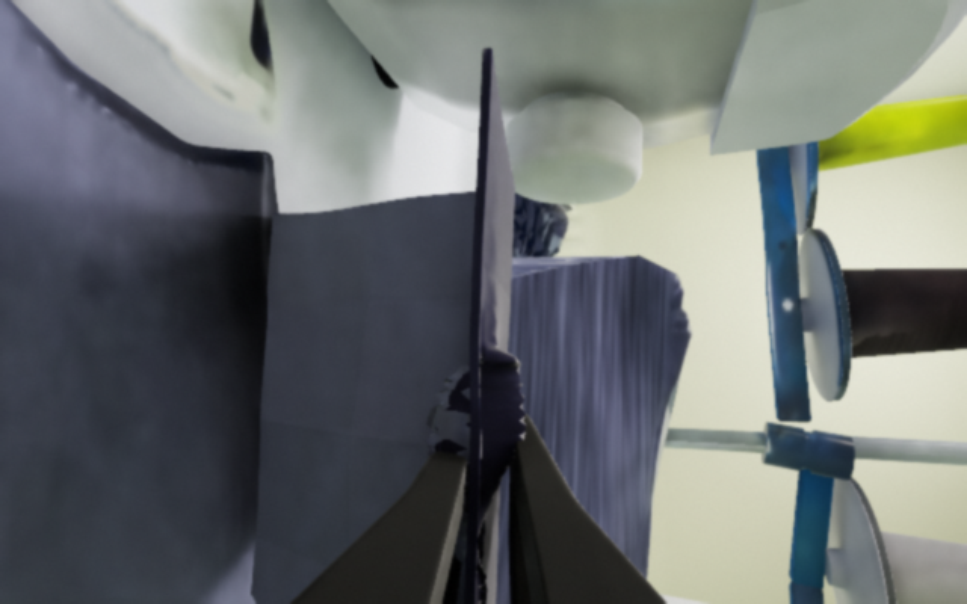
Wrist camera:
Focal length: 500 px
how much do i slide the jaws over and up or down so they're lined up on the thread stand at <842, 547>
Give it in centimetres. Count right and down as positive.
(25.3, 26.0)

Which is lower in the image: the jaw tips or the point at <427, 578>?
the point at <427, 578>

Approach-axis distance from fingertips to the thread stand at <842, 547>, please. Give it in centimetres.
15.5

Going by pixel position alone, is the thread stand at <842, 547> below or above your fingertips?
below

